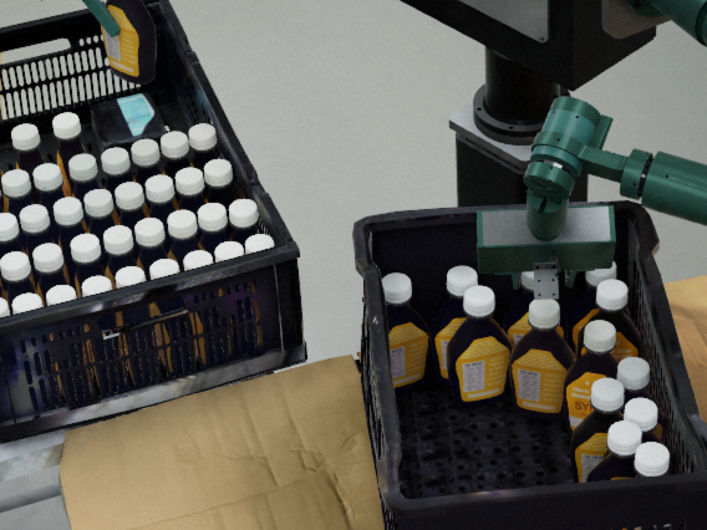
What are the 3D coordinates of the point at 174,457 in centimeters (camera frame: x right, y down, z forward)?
(-22.0, 23.7, 254.8)

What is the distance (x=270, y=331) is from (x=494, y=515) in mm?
602

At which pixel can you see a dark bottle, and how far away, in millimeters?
(540,365), 2473 millimeters

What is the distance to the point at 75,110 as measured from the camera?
3.077 m

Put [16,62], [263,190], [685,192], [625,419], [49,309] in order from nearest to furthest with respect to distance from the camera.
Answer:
1. [685,192]
2. [625,419]
3. [49,309]
4. [263,190]
5. [16,62]

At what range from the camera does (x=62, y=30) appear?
2.987 m

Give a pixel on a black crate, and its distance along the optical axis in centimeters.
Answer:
[279,268], 258.6 centimeters

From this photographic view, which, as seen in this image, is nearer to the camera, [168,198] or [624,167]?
[624,167]

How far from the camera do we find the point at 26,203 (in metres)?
2.748

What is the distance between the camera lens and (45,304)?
2637mm

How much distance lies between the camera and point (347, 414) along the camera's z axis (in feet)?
8.448

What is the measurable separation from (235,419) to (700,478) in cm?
68.6

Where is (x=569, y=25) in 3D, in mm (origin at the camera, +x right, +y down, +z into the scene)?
(266, -295, 2547)

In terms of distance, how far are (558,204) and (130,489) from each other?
2.260 feet

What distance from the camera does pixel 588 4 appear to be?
2.541 metres

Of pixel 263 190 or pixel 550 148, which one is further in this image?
pixel 263 190

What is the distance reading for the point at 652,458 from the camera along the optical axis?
224.5 centimetres

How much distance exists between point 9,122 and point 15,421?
2.060ft

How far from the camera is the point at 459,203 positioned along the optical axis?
115.39 inches
